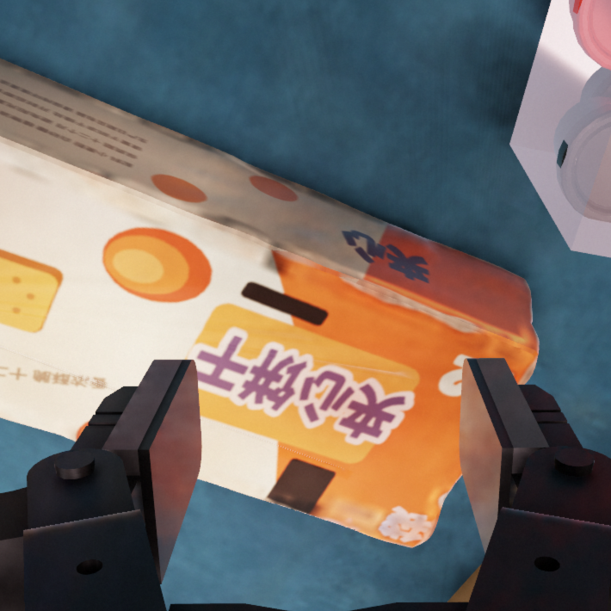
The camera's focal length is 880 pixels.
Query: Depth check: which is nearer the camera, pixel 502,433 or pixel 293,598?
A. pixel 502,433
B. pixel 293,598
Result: A
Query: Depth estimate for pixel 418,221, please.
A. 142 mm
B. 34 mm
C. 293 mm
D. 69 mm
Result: C
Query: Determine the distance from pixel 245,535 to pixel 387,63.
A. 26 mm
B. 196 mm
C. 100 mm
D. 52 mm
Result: B
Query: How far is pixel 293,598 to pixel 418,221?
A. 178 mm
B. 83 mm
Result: A
